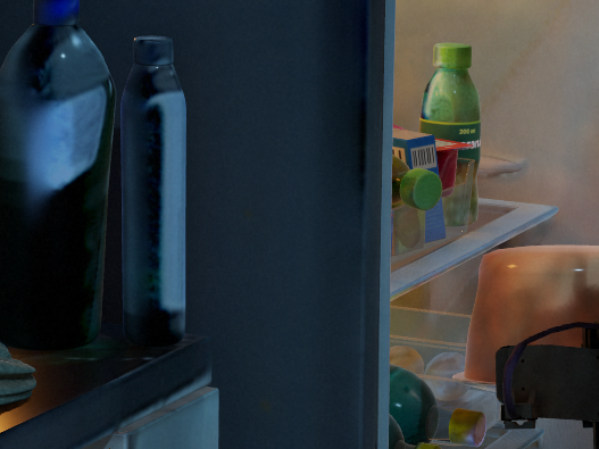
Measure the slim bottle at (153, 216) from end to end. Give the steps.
Actual size ≈ 17.6 cm
Endpoints: (153, 65), (153, 346)
Size in the image = 346 - 65 = 281 px
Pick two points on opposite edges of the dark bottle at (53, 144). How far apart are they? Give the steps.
Actual size ≈ 20.2 cm
Endpoints: (53, 26), (53, 351)
Size in the image = 351 - 26 = 325 px
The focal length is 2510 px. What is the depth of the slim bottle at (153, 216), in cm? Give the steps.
Distance from the camera = focal length × actual size / size in the image = 2510 × 17.6 / 281 = 157.2 cm
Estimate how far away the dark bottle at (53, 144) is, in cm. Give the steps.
Distance from the camera = focal length × actual size / size in the image = 2510 × 20.2 / 325 = 156.0 cm
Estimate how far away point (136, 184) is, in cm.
154.4
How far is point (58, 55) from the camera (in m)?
1.490
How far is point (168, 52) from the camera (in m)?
1.532
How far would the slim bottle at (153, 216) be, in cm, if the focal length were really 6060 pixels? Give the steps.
Distance from the camera = focal length × actual size / size in the image = 6060 × 17.6 / 281 = 379.6 cm
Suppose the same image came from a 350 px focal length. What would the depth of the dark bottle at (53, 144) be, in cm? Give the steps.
Distance from the camera = focal length × actual size / size in the image = 350 × 20.2 / 325 = 21.8 cm
